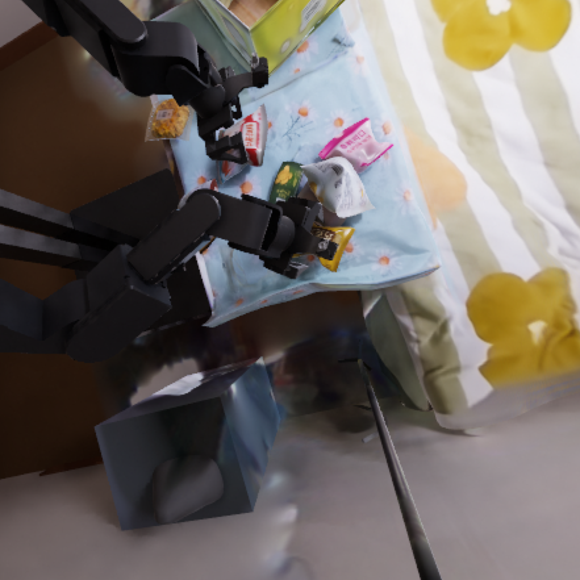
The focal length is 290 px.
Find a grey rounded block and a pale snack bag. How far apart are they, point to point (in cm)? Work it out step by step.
Grey rounded block: at (187, 491), depth ≈ 69.3 cm
Pale snack bag: at (339, 184), depth ≈ 49.3 cm
Difference in the image plane ≈ 70.0 cm
Depth difference = 69.3 − 49.3 = 20.0 cm
Distance = √(difference in the image plane² + depth difference²) = √(70.0² + 20.0²) = 72.8 cm
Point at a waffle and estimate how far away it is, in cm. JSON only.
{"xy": [167, 119], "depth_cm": 62.9}
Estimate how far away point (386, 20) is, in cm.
71.8
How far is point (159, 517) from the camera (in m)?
0.646
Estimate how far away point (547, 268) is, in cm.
62.9
